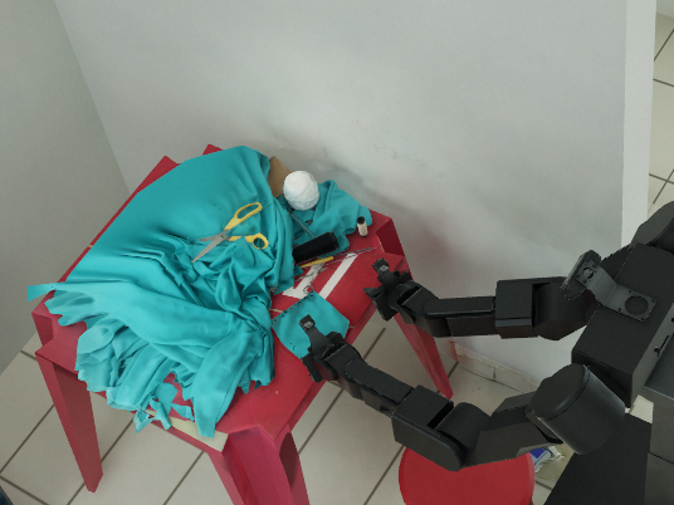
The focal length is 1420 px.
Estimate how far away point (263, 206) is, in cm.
329.2
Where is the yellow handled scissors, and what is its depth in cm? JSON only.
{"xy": [214, 240], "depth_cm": 325.3}
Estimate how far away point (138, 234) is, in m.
3.35
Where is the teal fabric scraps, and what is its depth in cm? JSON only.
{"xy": [165, 401], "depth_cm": 311.1}
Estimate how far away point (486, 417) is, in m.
2.73
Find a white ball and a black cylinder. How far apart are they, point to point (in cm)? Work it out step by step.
White ball: at (302, 199), depth ≈ 330.2 cm
Black cylinder: at (323, 245), depth ≈ 323.8 cm
Difference in the image plane ≈ 11.7 cm
Depth difference = 330.2 − 323.8 = 6.4 cm
Total distance = √(difference in the image plane² + depth difference²) = √(11.7² + 6.4²) = 13.3 cm
